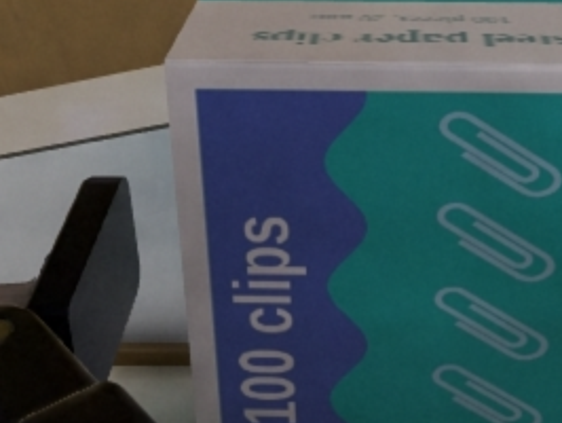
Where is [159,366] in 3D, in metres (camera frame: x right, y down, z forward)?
(-0.027, 0.035, 0.245)

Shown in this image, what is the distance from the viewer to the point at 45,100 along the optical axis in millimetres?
251

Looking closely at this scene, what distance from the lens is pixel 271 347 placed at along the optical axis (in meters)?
0.172

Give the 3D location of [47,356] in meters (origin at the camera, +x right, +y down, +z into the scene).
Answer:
(-0.027, 0.017, 0.129)

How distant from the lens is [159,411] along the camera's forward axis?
0.766 ft

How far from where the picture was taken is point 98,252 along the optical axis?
156 mm

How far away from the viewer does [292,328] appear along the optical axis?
0.169 metres

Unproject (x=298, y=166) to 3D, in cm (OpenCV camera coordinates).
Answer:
(0.3, -0.7, 15.4)

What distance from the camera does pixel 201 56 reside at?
0.149 meters

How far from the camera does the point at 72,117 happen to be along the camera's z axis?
237mm

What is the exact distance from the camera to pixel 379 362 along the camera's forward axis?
171 mm

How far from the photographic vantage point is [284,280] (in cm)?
16.5
